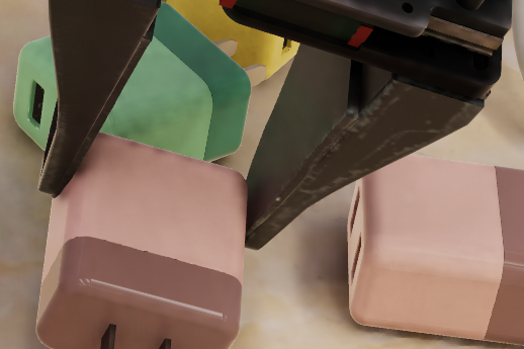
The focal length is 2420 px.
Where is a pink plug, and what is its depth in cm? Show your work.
Position in the image: (165, 298)
Edges: (45, 250), (242, 275)
Span in the image = √((242 - 45)² + (275 - 250)²) = 199 px
True span ≈ 4.4 cm
Depth = focal length × true span / span in the image = 2420 × 4.4 / 199 = 53.5 cm
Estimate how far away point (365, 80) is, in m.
0.51
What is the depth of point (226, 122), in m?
0.61
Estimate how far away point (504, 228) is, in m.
0.57
